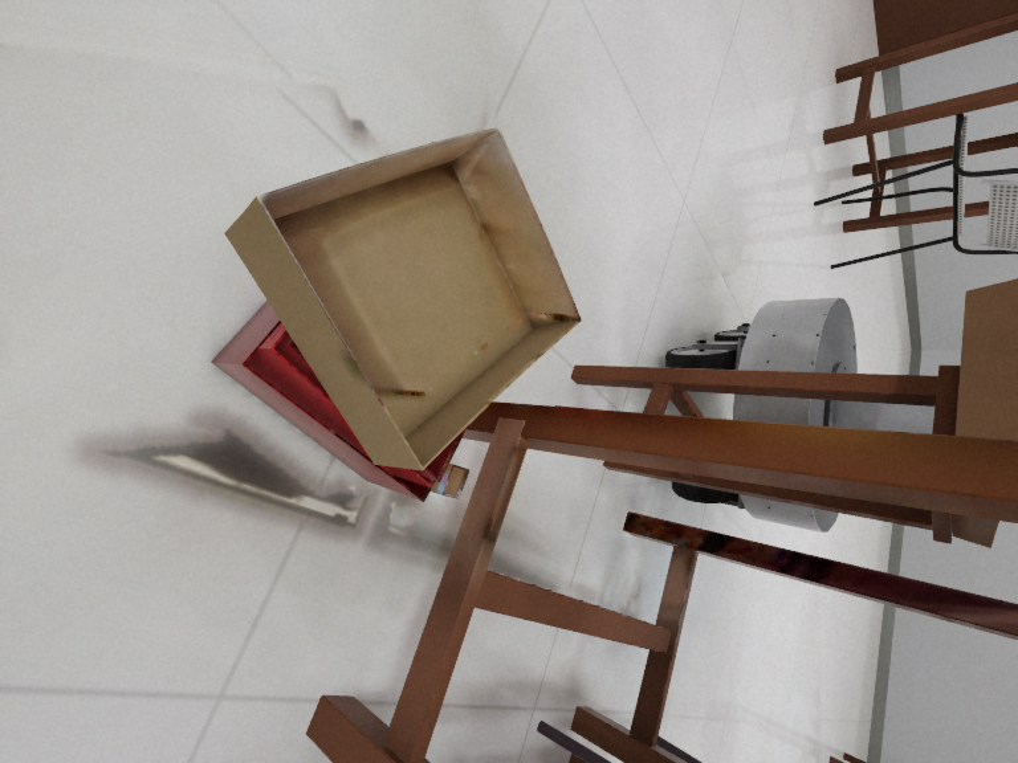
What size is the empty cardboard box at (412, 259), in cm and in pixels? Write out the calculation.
True span ≈ 25.9 cm
Opposite edges: (352, 165), (499, 395)
Apparent span = √((499 − 352)² + (395 − 165)²) = 273 px
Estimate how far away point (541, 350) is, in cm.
60.2
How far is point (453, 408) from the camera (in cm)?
54.3
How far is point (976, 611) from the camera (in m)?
0.774
